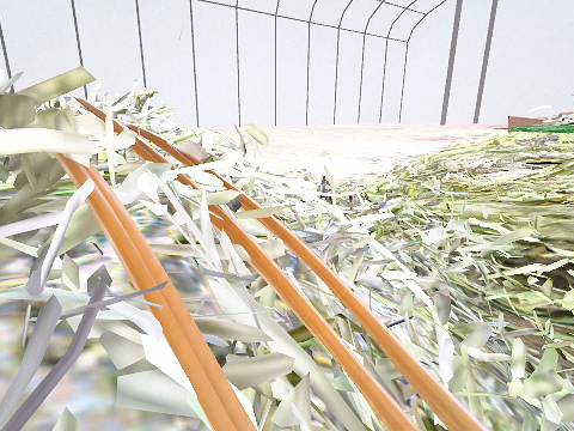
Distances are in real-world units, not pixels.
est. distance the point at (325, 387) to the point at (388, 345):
2.3cm
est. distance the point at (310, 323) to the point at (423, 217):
49.2cm
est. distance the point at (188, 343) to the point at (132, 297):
1.4cm
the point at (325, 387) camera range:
10.0cm
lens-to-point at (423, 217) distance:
53.9cm
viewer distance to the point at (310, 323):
9.3cm
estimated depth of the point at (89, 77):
10.6cm
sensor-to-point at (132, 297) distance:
6.3cm
